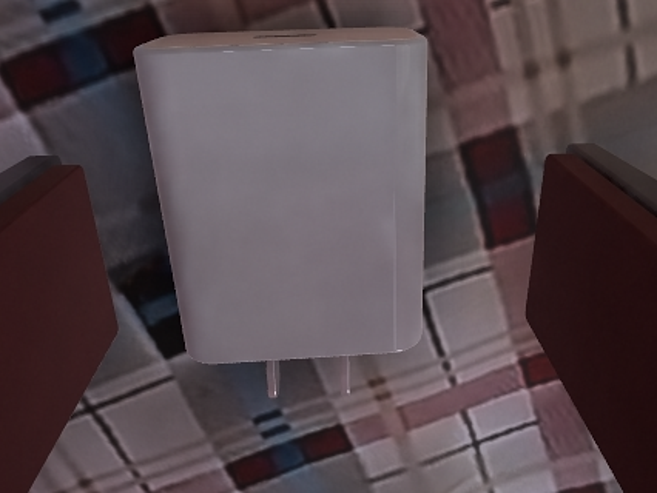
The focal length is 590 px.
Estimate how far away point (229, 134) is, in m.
0.075
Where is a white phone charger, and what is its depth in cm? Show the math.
Location: (262, 139)
Edges: (279, 30), (286, 358)
Size in the image = √((286 − 279)² + (358 − 30)²) = 328 px
Real size ≈ 4.6 cm
Distance = focal length × real size ÷ size in the image = 590 × 4.6 ÷ 328 = 8.3 cm
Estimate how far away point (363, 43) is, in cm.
7.2
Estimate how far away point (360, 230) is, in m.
0.082
